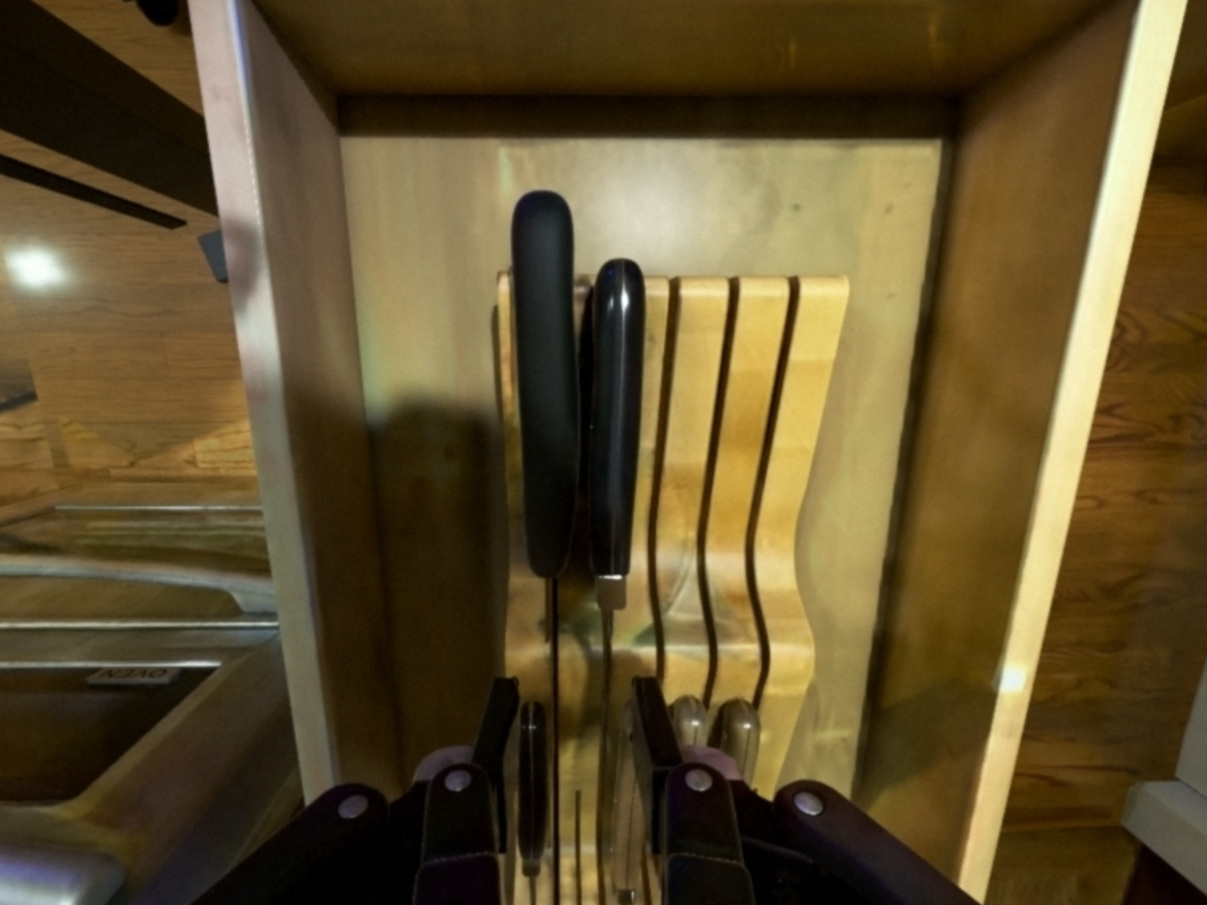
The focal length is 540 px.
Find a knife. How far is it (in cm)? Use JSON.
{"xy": [539, 301], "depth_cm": 18.2}
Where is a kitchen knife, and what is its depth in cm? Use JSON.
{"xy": [611, 564], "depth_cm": 21.1}
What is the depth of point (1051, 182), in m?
0.188
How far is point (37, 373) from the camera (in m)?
0.990
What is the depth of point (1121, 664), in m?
1.235
